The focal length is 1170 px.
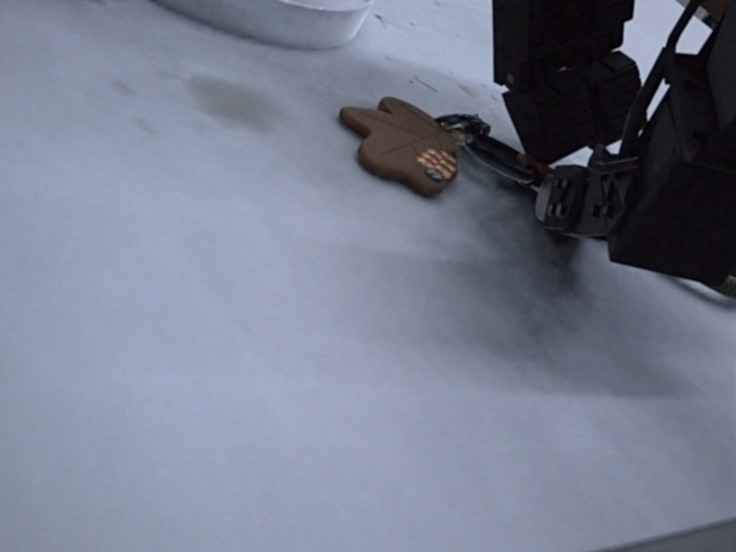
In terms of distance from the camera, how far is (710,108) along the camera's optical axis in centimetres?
29.0

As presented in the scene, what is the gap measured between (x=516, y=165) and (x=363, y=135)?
0.06 metres

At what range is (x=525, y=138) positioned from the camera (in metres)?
0.42

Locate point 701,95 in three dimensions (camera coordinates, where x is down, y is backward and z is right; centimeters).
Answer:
(-4.5, -29.3, 8.4)

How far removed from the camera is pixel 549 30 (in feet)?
1.31

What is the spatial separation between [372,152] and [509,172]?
0.201ft

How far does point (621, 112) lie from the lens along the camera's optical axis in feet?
1.42

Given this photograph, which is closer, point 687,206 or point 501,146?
point 687,206

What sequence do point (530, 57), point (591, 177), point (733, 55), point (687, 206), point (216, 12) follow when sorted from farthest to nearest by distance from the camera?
point (530, 57) → point (216, 12) → point (591, 177) → point (687, 206) → point (733, 55)

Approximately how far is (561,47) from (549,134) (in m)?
0.03

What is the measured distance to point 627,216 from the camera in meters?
0.30

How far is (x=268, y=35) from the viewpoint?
39.4cm

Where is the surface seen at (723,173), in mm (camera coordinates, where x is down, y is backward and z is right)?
(-25, -284, 86)

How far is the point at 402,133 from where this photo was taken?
379mm

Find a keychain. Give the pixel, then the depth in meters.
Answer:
[418,154], 0.372 meters

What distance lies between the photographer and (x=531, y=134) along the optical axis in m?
0.42

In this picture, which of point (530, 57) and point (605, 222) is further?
point (530, 57)

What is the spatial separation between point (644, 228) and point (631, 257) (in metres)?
0.01
